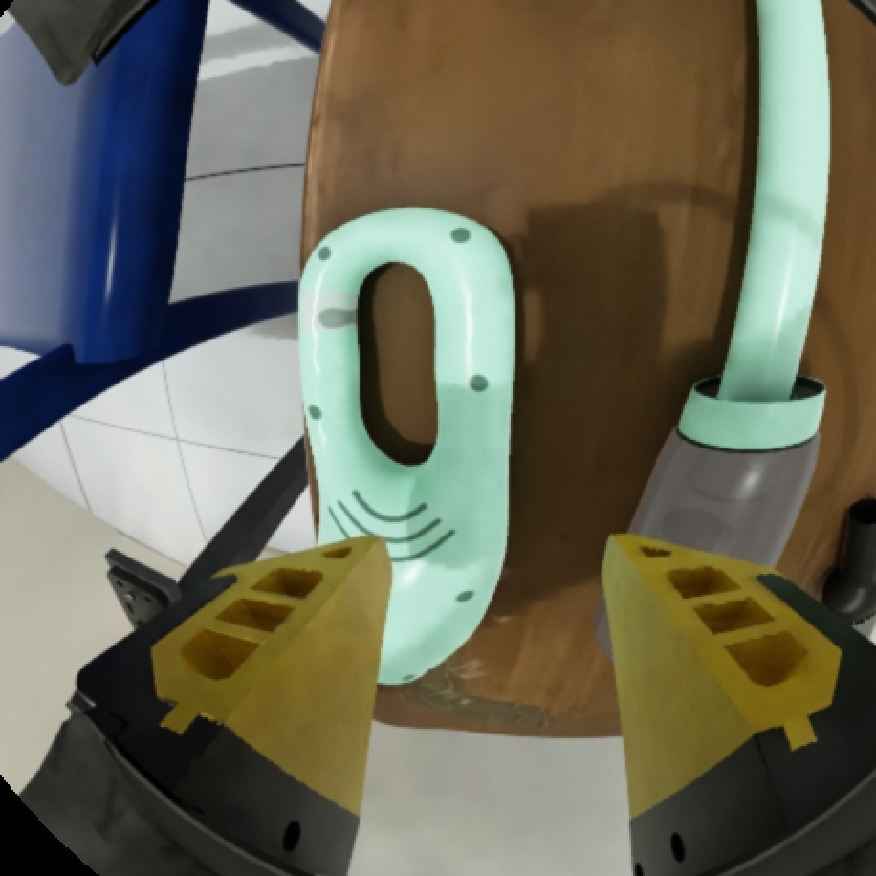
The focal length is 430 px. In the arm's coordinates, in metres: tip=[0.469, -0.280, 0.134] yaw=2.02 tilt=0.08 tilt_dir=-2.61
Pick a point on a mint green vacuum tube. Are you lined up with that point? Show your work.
Mint green vacuum tube: at (785, 247)
Going straight down, the gripper lands at: (500, 426)
Error right in the image ≈ 0.107 m
Error up in the image ≈ 0.070 m
Image right, in the arm's axes = (cos(yaw), sin(yaw)) = (cos(2.02), sin(2.02)) = (-0.434, 0.901)
Image up, in the arm's axes = (-sin(yaw), cos(yaw)) = (-0.901, -0.434)
Move = error right × image right + error up × image up = 0.107 × (-0.434, 0.901) + 0.070 × (-0.901, -0.434) = (-0.110, 0.066) m
New position = tip + move = (0.469, -0.280) + (-0.110, 0.066) = (0.359, -0.214) m
Distance to move = √((-0.110)² + 0.066²) = 0.128 m
Lined up (within 0.02 m)? 0.128 ≥ 0.02, so no
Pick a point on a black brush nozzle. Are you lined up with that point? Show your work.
Black brush nozzle: at (859, 588)
Going straight down, the gripper lands at: (500, 426)
Error right in the image ≈ 0.257 m
Error up in the image ≈ -0.142 m
Image right, in the arm's axes = (cos(yaw), sin(yaw)) = (cos(2.02), sin(2.02)) = (-0.434, 0.901)
Image up, in the arm's axes = (-sin(yaw), cos(yaw)) = (-0.901, -0.434)
Move = error right × image right + error up × image up = 0.257 × (-0.434, 0.901) + (-0.142) × (-0.901, -0.434) = (0.016, 0.293) m
New position = tip + move = (0.469, -0.280) + (0.016, 0.293) = (0.485, 0.013) m
Distance to move = √(0.016² + 0.293²) = 0.293 m
Lined up (within 0.02 m)? 0.293 ≥ 0.02, so no
